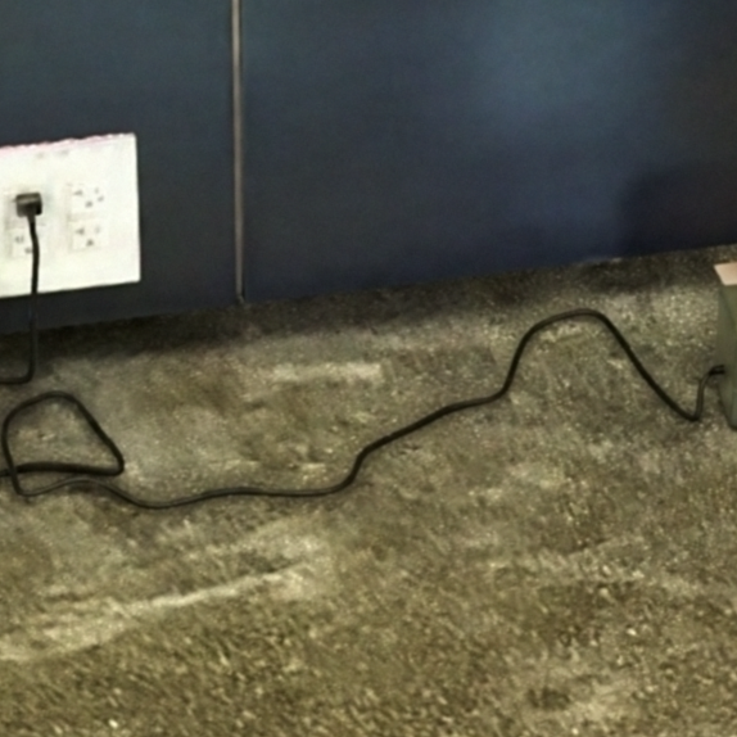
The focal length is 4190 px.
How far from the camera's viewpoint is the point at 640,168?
361.3 centimetres

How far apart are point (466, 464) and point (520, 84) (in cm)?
33.8

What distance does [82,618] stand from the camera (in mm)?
3270

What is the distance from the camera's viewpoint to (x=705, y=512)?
3.381m

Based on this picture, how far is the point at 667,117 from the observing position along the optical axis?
358.7 cm

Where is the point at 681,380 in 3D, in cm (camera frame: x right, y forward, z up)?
(26.3, 352.3, -1.0)

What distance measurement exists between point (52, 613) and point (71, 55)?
46.8 cm

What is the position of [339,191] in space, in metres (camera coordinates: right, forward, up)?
(-0.024, 3.559, 0.150)

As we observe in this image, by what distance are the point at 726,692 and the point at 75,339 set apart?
0.691m

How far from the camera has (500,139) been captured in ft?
11.689

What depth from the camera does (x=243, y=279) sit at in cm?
359.8

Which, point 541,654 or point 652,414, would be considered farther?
point 652,414

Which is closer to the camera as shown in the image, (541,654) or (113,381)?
(541,654)

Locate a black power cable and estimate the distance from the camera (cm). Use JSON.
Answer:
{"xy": [215, 493], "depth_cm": 338.8}

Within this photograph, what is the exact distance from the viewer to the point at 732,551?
3341 millimetres

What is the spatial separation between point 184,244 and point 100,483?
0.269m

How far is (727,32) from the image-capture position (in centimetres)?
354.8
